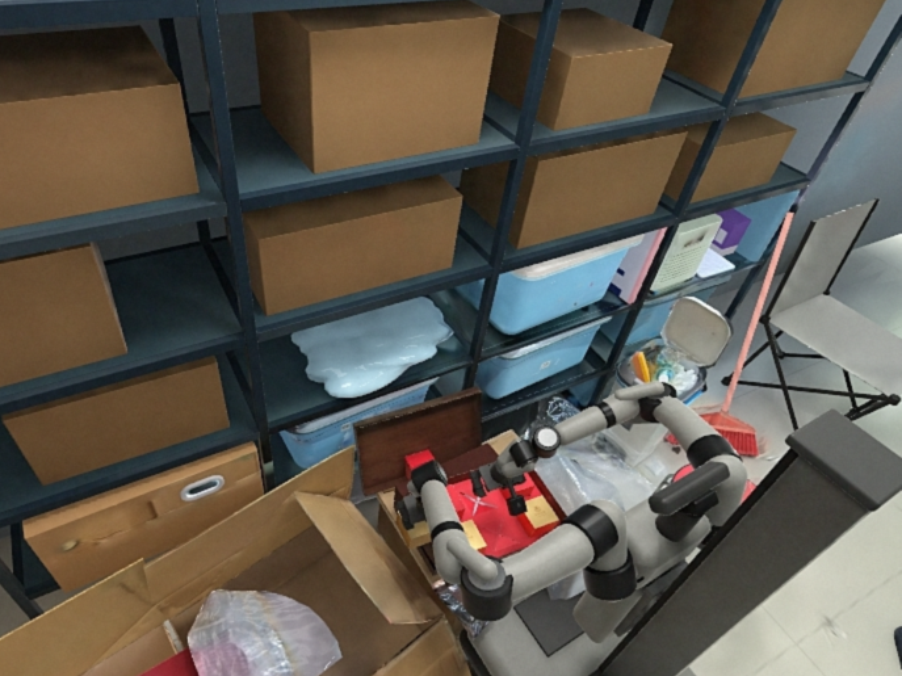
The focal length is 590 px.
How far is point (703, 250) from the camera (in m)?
1.942
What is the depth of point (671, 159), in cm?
160.9
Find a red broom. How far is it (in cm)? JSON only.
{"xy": [725, 425], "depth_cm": 229.5}
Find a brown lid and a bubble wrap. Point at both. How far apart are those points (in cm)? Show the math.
Brown lid: at (415, 428), depth ≈ 177.7 cm
Bubble wrap: at (247, 643), depth ≈ 140.7 cm
Gap across the image ≈ 61.7 cm
Depth gap = 177.7 - 140.7 = 37.0 cm
Distance = √(gap across the image² + depth gap²) = √(61.7² + 37.0²) = 71.9 cm
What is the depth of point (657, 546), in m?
1.119
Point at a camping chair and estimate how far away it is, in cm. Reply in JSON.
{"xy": [802, 313], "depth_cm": 245.1}
